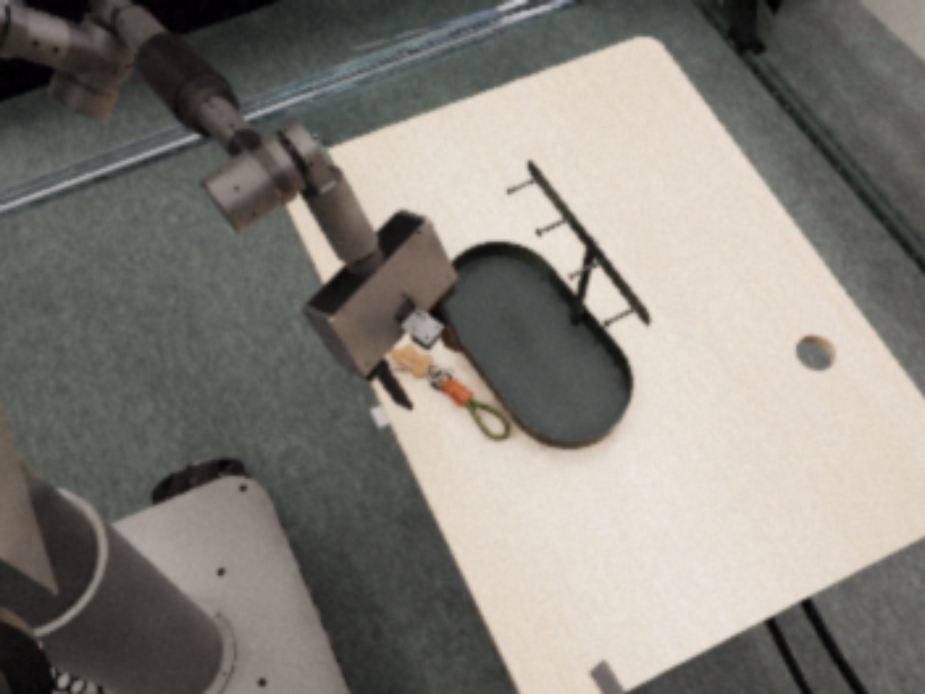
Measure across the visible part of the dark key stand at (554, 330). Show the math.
Physical size ≈ 28.6 cm
Edges: (487, 242), (622, 417)
Size in pixels = √((622 − 487)² + (417 − 242)²) = 221 px
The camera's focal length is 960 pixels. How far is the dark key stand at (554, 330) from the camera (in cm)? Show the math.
Depth = focal length × physical size / size in pixels = 960 × 28.6 / 221 = 124.2 cm
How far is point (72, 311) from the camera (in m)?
2.058
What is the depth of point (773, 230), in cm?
128.5
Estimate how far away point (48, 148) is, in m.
2.238
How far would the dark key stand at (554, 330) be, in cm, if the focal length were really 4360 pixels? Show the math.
Depth = focal length × physical size / size in pixels = 4360 × 28.6 / 221 = 564.2 cm
